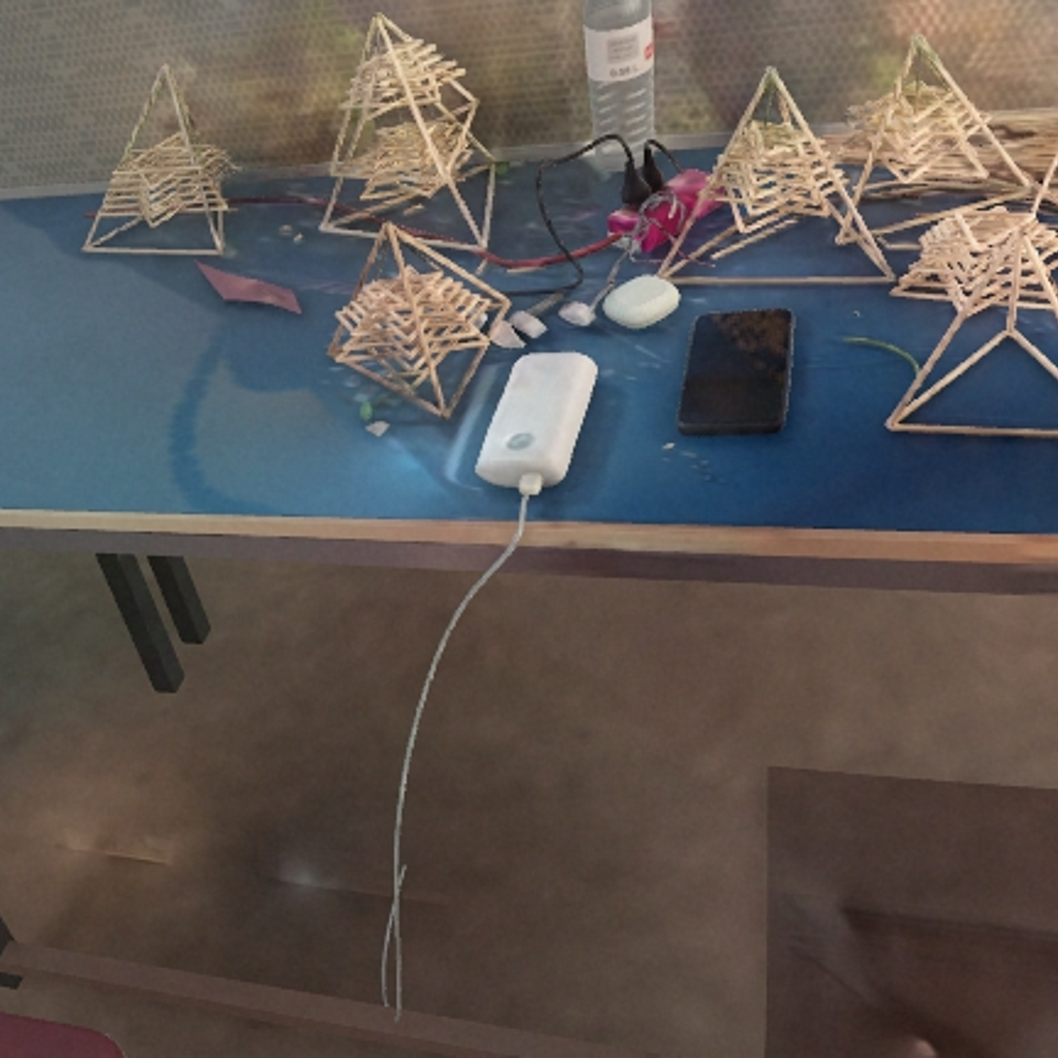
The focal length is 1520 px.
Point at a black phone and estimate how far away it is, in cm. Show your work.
Pixel: (738, 356)
Edge pixels: (683, 372), (791, 372)
Size in pixels = 791 - 683 = 108 px
Actual size ≈ 8.3 cm
Depth = focal length × actual size / size in pixels = 1520 × 8.3 / 108 = 116.8 cm
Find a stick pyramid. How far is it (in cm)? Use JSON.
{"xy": [1015, 238], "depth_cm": 103.4}
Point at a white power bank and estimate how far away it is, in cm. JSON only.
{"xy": [525, 432], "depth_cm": 118.2}
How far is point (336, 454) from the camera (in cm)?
127.9
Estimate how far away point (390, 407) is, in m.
1.313
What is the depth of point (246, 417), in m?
1.357
